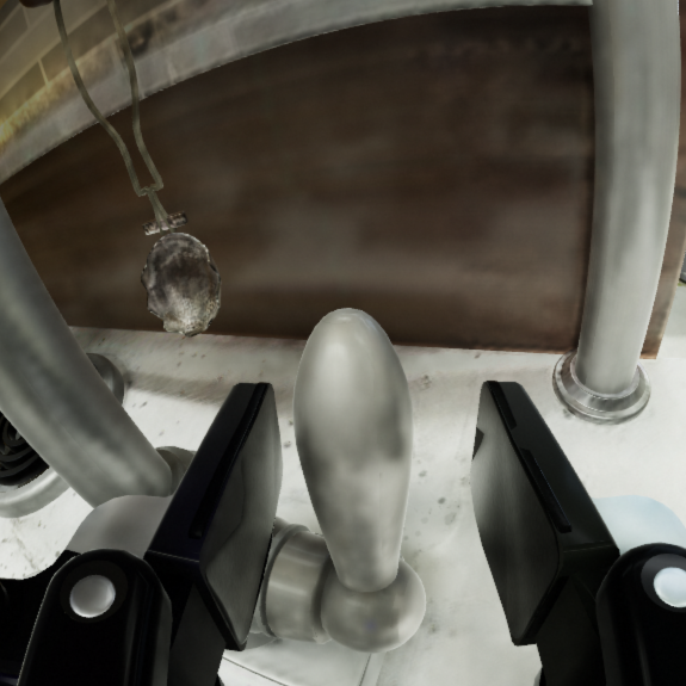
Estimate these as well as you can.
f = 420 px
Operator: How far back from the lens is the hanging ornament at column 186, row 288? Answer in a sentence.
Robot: Measured from the camera, the hanging ornament at column 186, row 288 is 15.8 centimetres away.
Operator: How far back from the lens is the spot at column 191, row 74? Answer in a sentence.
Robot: Measured from the camera, the spot at column 191, row 74 is 12.3 centimetres away.
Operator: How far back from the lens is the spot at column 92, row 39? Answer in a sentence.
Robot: Measured from the camera, the spot at column 92, row 39 is 12.0 centimetres away.
